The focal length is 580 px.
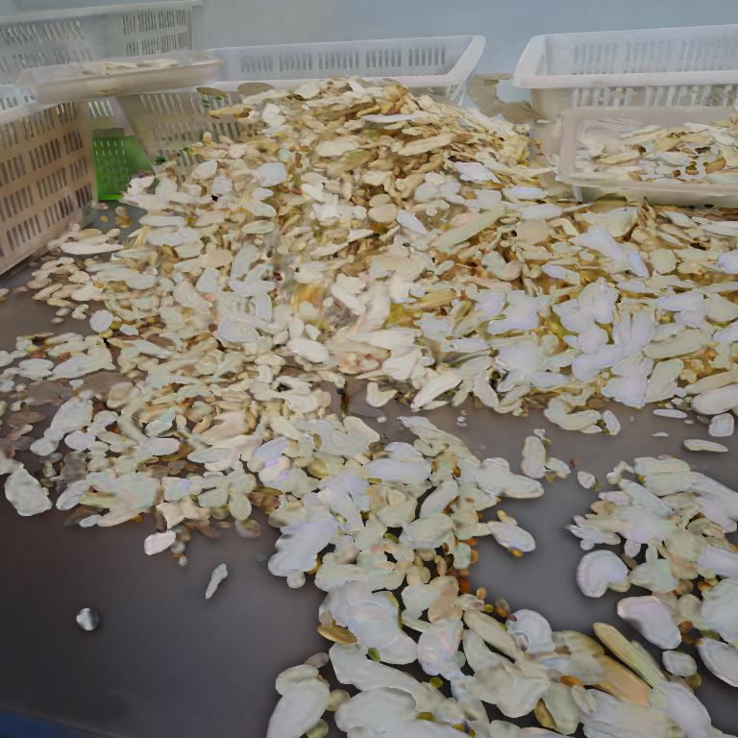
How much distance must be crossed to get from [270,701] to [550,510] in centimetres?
21.2

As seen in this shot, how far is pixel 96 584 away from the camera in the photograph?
0.37 meters

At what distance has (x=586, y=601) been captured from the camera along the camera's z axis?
0.34 meters

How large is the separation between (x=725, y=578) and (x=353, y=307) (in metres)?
0.36

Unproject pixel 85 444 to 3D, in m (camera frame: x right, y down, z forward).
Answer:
(-0.231, 0.061, 0.475)

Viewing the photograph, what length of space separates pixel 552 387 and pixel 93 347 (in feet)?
1.50

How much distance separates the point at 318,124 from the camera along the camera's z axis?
62.5cm

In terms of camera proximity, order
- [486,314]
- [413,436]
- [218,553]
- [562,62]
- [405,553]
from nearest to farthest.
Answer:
[405,553] < [218,553] < [413,436] < [486,314] < [562,62]

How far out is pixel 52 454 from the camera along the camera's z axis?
18.97 inches

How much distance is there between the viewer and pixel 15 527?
0.42 m

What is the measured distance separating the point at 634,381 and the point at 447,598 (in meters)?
0.26

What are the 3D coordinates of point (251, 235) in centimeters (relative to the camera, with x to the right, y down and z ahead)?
(-13.3, -15.0, 65.9)

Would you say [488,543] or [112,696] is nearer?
[112,696]

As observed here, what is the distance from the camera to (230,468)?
440 millimetres

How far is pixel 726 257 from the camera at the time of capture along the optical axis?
498 mm

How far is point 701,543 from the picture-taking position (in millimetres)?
357

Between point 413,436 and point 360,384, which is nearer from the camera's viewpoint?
point 413,436

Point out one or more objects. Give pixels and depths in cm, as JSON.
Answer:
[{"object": "plastic basket", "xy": [71, 125], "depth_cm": 86.0}]
